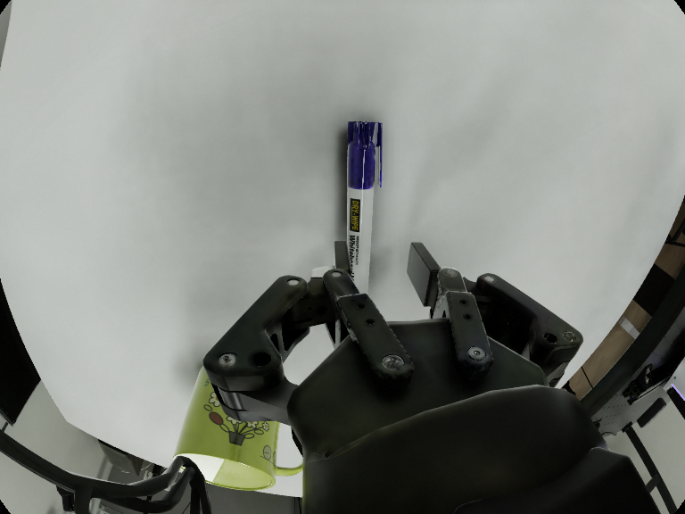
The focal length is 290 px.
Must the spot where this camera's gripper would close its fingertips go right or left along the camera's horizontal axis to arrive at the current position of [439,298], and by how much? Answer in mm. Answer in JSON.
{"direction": "right", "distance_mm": 21}

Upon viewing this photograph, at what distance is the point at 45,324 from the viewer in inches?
8.24

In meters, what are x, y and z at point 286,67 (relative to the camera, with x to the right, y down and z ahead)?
(-0.031, -0.105, 0.135)

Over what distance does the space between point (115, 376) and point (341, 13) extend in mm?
405

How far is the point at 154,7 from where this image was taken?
4.05 inches

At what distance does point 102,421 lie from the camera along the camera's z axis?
1.015 feet

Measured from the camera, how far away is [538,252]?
0.20 m

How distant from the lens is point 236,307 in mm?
207

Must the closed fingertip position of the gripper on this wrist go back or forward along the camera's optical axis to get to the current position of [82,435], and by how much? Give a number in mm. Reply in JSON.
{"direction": "forward", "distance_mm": 725}

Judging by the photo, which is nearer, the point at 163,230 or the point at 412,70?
the point at 412,70

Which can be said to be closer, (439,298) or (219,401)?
(219,401)

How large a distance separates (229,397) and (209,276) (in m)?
0.14

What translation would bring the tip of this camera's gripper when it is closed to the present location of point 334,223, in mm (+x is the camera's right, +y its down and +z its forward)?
(-26, -20, 9)

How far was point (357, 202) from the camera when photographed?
160mm

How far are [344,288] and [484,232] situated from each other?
0.13 m

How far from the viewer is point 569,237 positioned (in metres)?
0.20

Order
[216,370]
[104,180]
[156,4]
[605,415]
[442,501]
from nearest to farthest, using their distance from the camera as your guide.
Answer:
[442,501] → [216,370] → [156,4] → [104,180] → [605,415]

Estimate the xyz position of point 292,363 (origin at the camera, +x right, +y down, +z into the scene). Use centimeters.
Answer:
(-4.4, 9.3, 23.9)

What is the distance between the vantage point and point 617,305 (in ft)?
0.83

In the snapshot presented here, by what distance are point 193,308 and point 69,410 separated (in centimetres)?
46.7

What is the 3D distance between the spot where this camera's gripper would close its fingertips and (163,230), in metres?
0.15

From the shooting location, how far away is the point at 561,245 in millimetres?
202

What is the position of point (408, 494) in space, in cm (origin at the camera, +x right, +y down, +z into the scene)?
(0.9, 3.4, 3.1)

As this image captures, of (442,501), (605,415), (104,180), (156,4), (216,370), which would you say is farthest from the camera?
(605,415)

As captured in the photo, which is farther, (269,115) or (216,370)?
(269,115)

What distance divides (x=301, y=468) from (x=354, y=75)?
0.956ft

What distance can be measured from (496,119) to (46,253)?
38.8 cm
